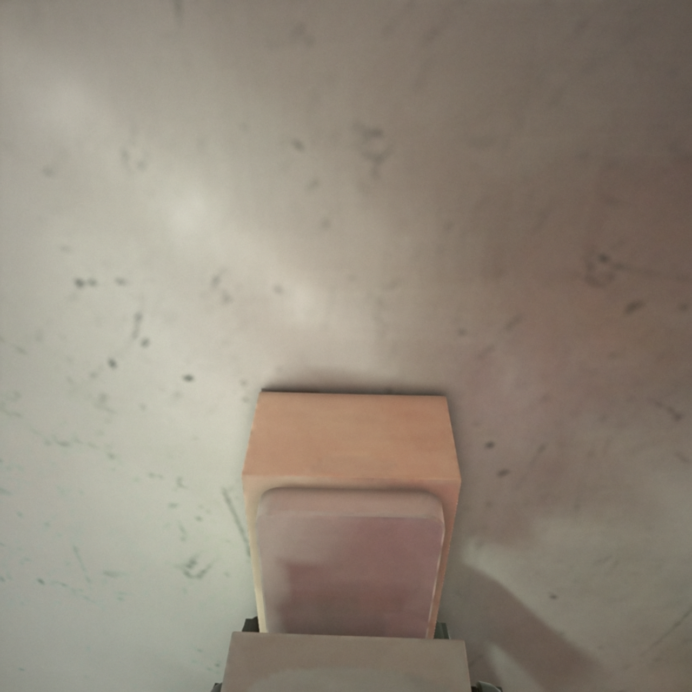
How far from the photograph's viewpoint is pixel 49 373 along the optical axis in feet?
0.336

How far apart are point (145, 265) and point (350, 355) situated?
3.4 cm

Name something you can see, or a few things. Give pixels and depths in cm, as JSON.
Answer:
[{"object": "long white toy brick", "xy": [348, 507], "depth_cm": 8.5}]

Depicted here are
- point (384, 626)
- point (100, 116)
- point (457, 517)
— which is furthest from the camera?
point (457, 517)

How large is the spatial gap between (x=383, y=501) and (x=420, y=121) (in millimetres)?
52

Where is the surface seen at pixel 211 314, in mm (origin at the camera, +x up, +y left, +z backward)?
(5, 21, -95)

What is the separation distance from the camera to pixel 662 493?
116 millimetres

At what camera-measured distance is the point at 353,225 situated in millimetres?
86

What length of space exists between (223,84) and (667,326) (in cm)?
7.4

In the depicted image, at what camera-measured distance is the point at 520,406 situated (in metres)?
0.104

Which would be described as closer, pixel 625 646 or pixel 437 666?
pixel 437 666

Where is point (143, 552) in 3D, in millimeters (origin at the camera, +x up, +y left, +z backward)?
(-44, 43, -129)

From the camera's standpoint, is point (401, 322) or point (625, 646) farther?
point (625, 646)

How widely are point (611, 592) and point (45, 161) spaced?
0.448ft

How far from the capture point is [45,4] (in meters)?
0.072

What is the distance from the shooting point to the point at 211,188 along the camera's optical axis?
0.275ft

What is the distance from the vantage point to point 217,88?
0.076 metres

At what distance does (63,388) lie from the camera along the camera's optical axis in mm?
104
